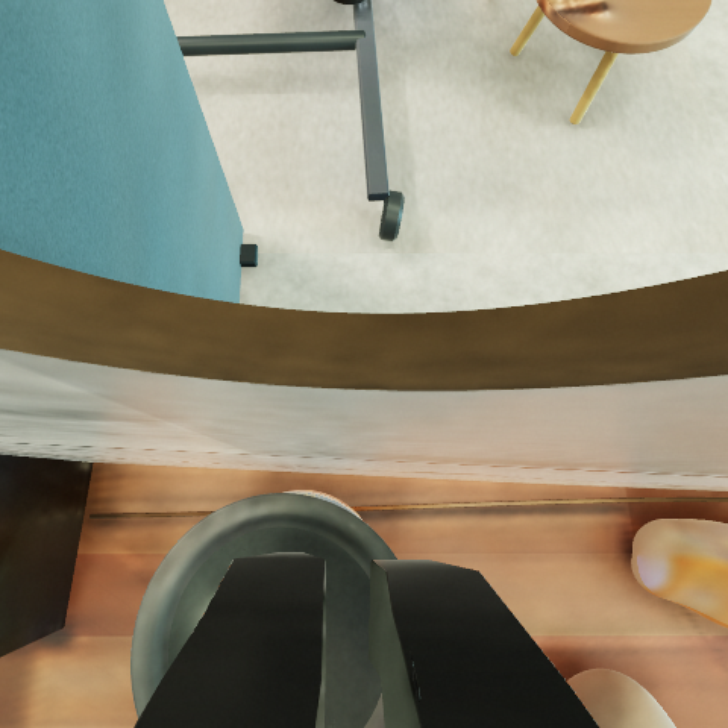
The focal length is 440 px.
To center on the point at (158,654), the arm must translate left.
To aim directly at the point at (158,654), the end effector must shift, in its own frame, down.
